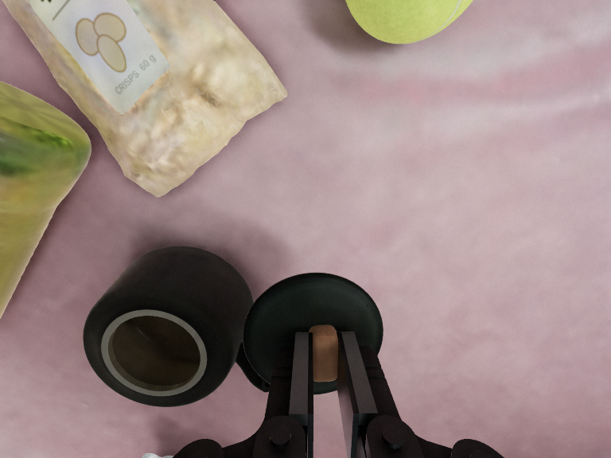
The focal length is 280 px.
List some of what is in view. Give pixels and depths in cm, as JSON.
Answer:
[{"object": "black container", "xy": [171, 335], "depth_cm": 20.9}, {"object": "beige snack bag", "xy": [117, 67], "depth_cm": 13.7}]

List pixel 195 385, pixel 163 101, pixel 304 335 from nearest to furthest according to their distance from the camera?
1. pixel 304 335
2. pixel 163 101
3. pixel 195 385

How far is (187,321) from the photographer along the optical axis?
5.84 inches

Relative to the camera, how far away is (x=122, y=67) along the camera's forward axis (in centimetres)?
13.6

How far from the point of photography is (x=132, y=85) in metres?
0.14

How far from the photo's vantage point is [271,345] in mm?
113

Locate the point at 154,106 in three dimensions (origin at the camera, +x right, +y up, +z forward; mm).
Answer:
(-76, 62, 140)

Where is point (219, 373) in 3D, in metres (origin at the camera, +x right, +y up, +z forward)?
(-0.050, -0.084, 0.160)

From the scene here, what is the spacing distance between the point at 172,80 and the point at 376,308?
146 mm

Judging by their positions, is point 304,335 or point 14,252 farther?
point 14,252

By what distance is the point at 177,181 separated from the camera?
0.17 m

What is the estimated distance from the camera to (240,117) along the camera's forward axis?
162mm

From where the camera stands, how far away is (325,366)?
0.10 m

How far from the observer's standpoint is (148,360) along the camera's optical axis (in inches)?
7.70

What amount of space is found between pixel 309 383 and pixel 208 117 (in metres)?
0.14

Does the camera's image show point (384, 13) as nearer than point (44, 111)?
Yes

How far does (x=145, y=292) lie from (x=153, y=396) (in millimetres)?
68
